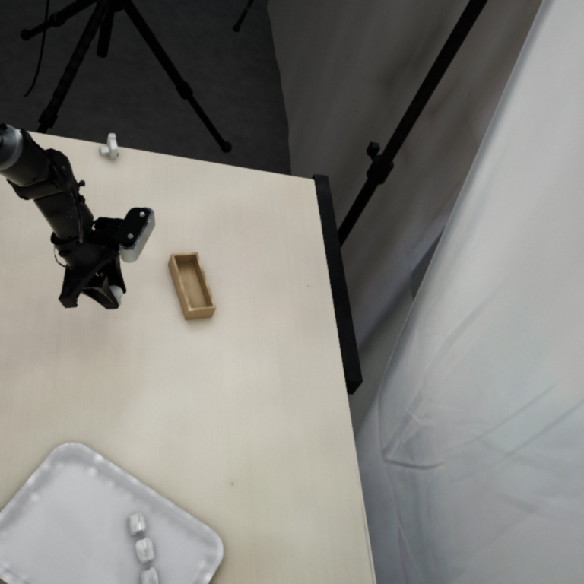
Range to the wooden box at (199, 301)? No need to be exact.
about 1.3 m

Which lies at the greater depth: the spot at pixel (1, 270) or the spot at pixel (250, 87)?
the spot at pixel (250, 87)

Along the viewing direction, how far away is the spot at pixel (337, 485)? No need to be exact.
about 1.2 m

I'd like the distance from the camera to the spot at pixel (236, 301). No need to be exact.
about 1.3 m

